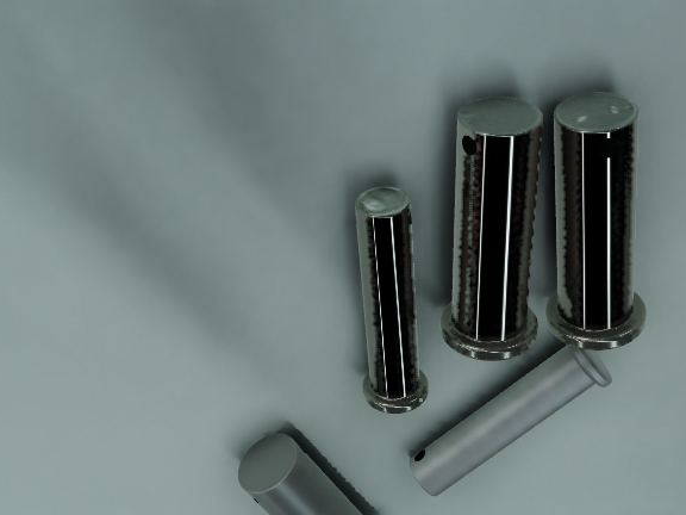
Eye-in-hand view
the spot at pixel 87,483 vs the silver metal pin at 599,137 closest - The silver metal pin at 599,137
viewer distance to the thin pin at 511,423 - 310 millimeters
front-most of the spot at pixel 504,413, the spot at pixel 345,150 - The spot at pixel 345,150
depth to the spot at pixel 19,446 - 283 millimeters
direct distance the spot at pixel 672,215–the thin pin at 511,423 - 74 millimeters
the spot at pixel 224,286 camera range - 270 millimeters
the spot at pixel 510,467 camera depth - 345 millimeters
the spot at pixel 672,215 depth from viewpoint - 297 millimeters
